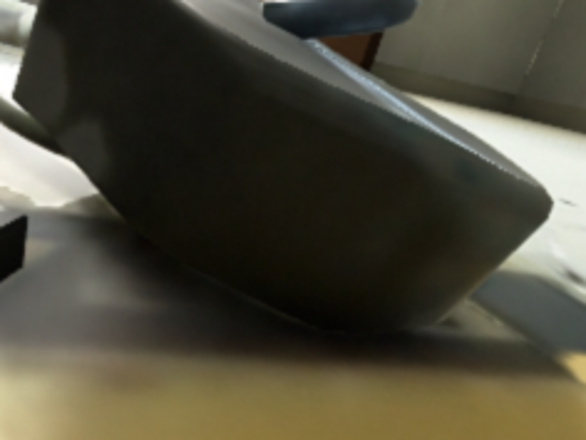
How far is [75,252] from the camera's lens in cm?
9.6

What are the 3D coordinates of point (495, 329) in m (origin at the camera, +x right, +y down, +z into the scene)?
(0.045, 0.027, 0.136)

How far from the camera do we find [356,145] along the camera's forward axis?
0.280 ft

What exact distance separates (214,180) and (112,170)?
0.078 feet

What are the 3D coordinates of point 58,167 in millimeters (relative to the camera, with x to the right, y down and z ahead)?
(-78, -17, 145)

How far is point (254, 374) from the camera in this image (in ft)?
0.261

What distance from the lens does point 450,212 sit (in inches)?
3.74

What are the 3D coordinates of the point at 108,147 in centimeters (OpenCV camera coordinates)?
(-3.9, -1.5, 9.4)

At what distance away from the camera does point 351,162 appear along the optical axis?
8.7cm

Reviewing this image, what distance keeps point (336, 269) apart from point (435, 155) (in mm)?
26

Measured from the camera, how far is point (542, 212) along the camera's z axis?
0.114 meters

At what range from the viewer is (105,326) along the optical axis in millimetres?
76

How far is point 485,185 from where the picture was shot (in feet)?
0.311

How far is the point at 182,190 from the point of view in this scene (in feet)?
0.288
